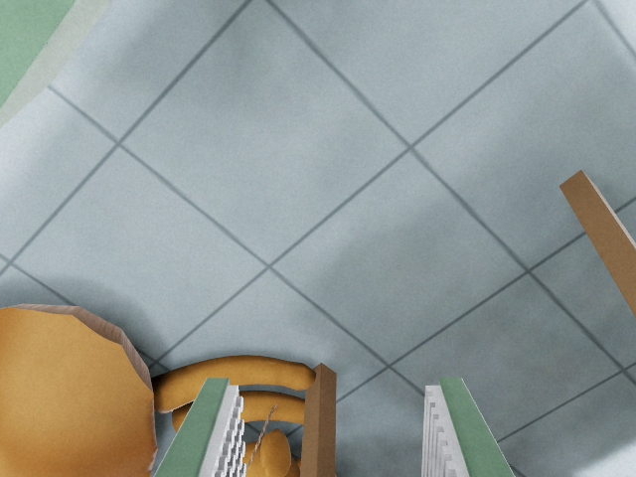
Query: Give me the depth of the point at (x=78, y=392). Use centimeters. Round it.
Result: 113 centimeters.
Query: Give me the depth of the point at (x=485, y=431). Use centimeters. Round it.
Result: 11 centimeters.
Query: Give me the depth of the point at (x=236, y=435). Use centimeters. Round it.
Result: 13 centimeters.
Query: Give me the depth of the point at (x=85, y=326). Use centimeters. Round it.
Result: 114 centimeters.
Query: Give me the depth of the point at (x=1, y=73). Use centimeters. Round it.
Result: 66 centimeters.
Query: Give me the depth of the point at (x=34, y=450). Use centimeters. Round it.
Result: 111 centimeters.
